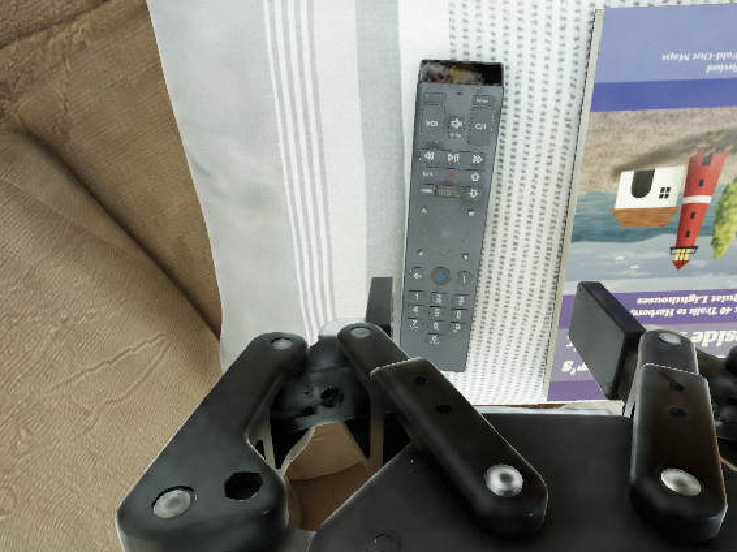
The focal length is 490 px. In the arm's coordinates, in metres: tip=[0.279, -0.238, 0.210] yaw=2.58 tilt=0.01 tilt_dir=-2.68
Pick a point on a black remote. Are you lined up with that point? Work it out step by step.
Black remote: pixel (440, 249)
Spot straight below the gripper: (447, 216)
Offset right in the picture ≈ -0.002 m
Offset up in the picture ≈ -0.020 m
Picture right, in the arm's axes = (cos(yaw), sin(yaw)) = (cos(2.58), sin(2.58)) = (-0.846, 0.533)
Picture up, in the arm's axes = (-sin(yaw), cos(yaw)) = (-0.533, -0.846)
Move = offset right × picture right + offset up × picture up = -0.002 × (-0.846, 0.533) + (-0.020) × (-0.533, -0.846) = (0.012, 0.016) m
Target = tip + move = (0.279, -0.238) + (0.012, 0.016) = (0.291, -0.222) m
Distance to move = √(0.012² + 0.016²) = 0.02000 m
Lined up (within 0.02 m)? 0.02000 ≥ 0.02, so no
